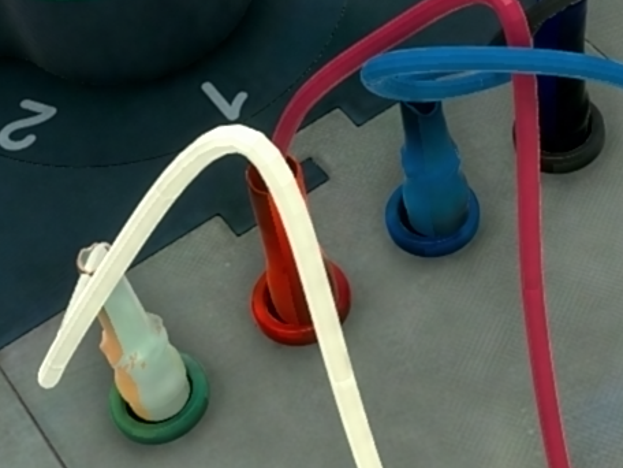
<question>Please tell me whether point 209,366 or the white wire at pixel 73,327 is farther from the camera. Reply in plain English.</question>
<answer>In this photo, of point 209,366 and the white wire at pixel 73,327, the more distant one is point 209,366.</answer>
<question>Please tell me whether point 560,134 or point 540,398 is farther from the camera. Reply in plain English.</question>
<answer>In this photo, of point 560,134 and point 540,398, the more distant one is point 560,134.</answer>
<question>Please tell me whether the blue wire at pixel 381,74 or point 220,237 is farther from the camera. Reply in plain English.</question>
<answer>In this photo, of the blue wire at pixel 381,74 and point 220,237, the more distant one is point 220,237.</answer>
